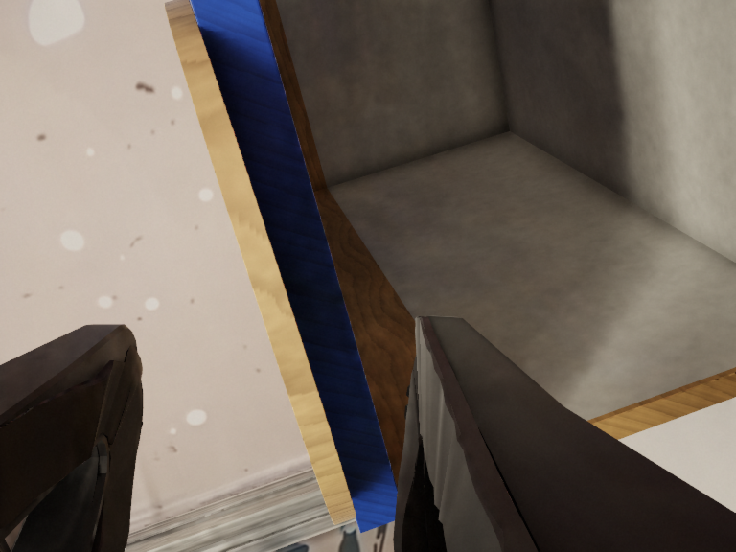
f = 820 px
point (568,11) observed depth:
31.8 cm
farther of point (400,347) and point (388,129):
point (388,129)
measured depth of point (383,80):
40.0 cm
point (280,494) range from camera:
56.3 cm
